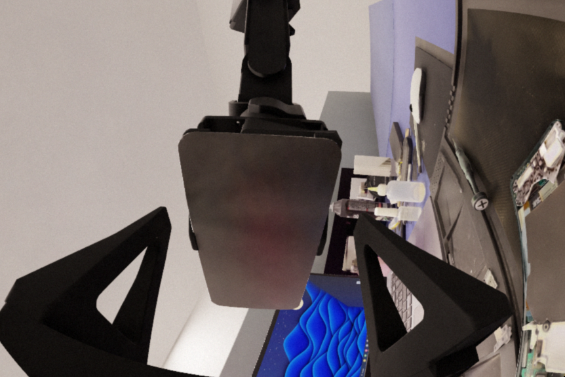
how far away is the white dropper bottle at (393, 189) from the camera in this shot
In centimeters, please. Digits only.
39.2
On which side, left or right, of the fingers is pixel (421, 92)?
right
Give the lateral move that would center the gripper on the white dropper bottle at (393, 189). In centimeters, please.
right 21.7
